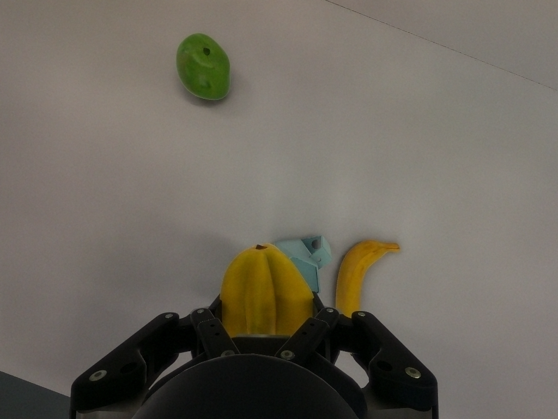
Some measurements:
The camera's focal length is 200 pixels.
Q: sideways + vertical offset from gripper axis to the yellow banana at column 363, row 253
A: 144 mm right, 17 mm up
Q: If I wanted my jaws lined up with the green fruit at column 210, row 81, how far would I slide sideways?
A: 93 mm left
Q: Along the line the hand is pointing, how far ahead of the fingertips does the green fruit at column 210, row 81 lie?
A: 103 mm
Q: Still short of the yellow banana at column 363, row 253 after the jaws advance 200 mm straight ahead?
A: no
